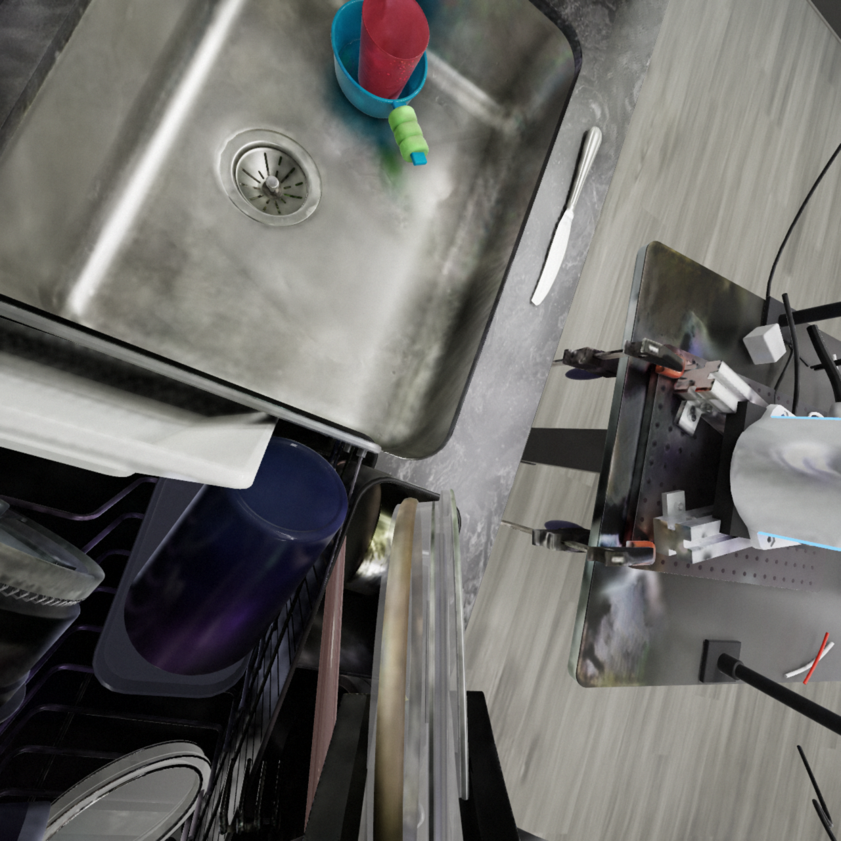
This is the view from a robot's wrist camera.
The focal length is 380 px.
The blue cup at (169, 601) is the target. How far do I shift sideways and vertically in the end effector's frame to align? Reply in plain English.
Move 10.9cm left and 1.4cm down.
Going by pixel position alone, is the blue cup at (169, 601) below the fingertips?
No.
